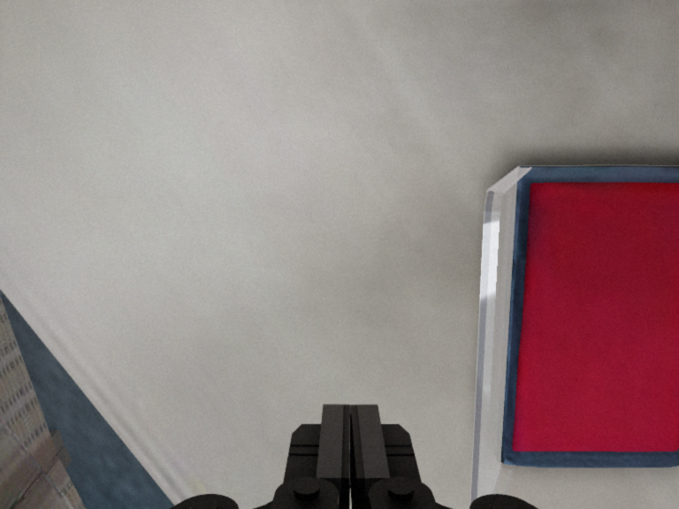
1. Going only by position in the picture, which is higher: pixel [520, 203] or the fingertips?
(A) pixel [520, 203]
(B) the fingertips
A
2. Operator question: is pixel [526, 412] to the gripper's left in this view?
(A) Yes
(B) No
B
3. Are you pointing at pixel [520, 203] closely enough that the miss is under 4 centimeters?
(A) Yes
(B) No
B
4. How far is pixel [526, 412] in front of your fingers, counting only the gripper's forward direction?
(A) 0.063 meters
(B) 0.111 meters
B
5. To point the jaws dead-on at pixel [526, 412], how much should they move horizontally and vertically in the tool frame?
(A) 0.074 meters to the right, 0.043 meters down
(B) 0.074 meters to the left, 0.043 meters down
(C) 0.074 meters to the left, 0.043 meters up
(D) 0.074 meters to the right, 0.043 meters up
A
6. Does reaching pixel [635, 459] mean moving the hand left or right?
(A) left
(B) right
B
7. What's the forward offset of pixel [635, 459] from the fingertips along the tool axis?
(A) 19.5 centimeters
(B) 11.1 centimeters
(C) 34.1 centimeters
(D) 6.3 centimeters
B
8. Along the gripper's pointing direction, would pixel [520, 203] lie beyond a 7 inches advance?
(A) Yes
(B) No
B
